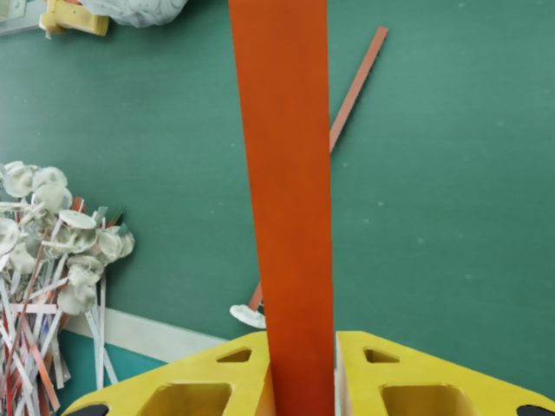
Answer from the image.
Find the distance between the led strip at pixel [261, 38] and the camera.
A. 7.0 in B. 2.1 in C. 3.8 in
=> B. 2.1 in
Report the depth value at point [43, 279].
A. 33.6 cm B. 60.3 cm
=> B. 60.3 cm
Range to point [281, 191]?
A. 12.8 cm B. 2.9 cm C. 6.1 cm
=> C. 6.1 cm
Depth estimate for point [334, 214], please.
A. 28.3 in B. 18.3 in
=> B. 18.3 in
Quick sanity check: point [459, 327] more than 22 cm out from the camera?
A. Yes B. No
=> A. Yes
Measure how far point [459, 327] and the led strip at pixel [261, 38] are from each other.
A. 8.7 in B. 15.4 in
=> B. 15.4 in
